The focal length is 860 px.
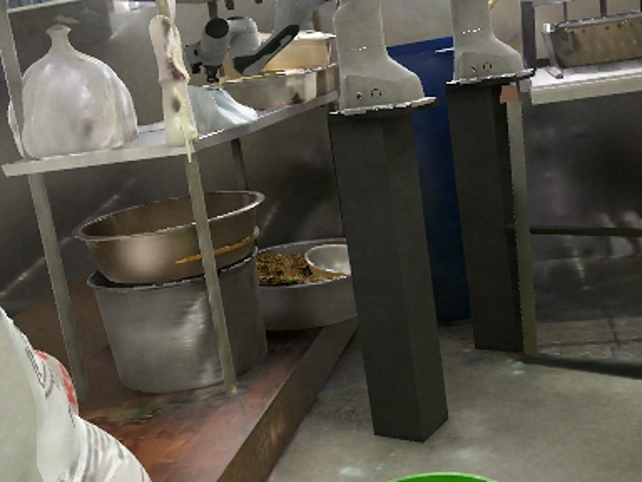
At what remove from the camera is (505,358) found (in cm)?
254.2

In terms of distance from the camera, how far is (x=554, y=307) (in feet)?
9.618

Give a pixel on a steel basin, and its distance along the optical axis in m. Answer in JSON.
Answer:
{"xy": [171, 223], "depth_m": 2.590}

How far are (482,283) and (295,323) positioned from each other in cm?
57.5

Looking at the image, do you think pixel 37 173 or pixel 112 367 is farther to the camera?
pixel 112 367

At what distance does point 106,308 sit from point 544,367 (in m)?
1.227

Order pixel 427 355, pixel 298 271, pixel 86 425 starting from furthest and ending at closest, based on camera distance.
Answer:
pixel 298 271
pixel 427 355
pixel 86 425

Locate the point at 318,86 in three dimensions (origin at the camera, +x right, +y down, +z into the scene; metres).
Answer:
(-0.009, -0.553, 3.066)

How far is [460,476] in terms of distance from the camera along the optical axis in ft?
4.281

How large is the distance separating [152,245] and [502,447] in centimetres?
97.6

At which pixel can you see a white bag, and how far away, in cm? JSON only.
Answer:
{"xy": [77, 87], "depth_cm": 206.6}

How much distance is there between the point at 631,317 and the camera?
8.958 ft

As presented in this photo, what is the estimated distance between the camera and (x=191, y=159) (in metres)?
2.057

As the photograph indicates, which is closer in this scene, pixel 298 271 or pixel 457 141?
pixel 457 141

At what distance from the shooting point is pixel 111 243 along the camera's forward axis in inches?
85.30

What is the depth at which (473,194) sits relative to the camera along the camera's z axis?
251.7cm

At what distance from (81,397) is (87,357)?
0.382 m

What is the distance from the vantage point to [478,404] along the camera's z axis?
89.14 inches

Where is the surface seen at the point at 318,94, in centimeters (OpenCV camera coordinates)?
(-0.9, -52.6, 308.0)
